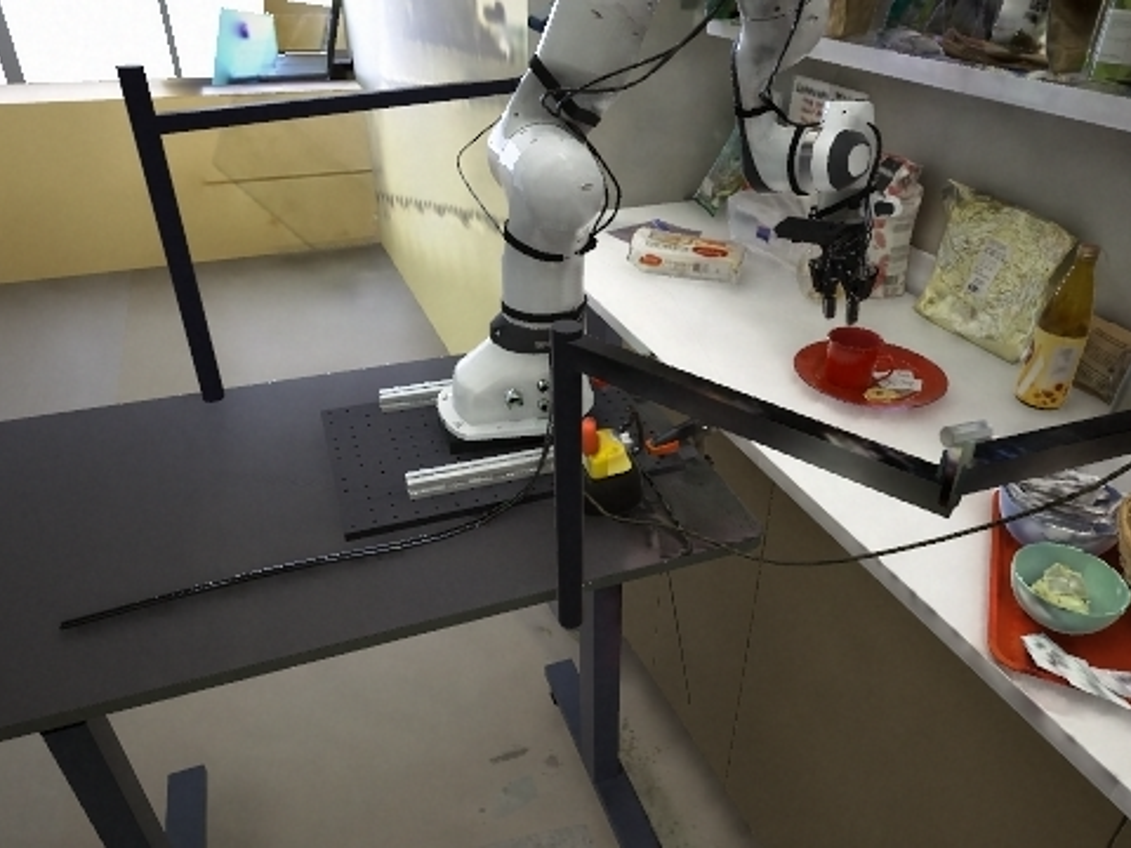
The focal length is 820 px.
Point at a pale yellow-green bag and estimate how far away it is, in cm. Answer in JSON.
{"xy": [1016, 253], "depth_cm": 149.6}
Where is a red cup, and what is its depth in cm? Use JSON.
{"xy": [858, 352], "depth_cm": 135.3}
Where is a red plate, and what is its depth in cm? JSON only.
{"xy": [816, 363], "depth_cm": 145.8}
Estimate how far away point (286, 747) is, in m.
1.805
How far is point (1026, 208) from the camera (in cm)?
150.0
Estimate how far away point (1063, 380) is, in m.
1.323
